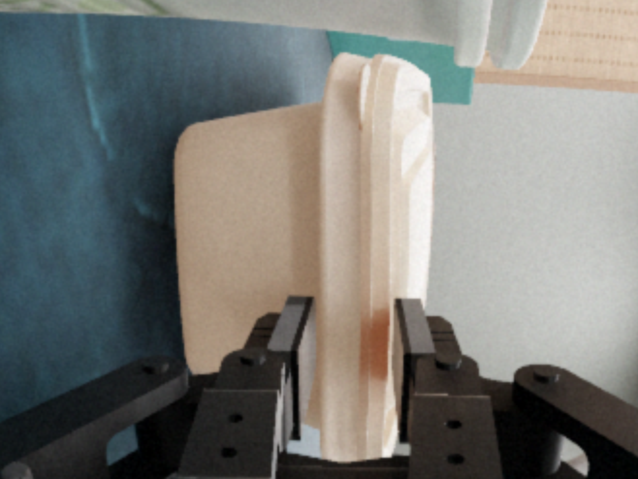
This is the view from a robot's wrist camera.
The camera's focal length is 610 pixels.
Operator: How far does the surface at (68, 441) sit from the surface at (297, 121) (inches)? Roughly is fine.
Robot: About 4 in.
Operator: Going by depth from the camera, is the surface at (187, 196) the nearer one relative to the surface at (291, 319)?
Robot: No.
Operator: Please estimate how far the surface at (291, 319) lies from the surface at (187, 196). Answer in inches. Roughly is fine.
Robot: About 2 in.
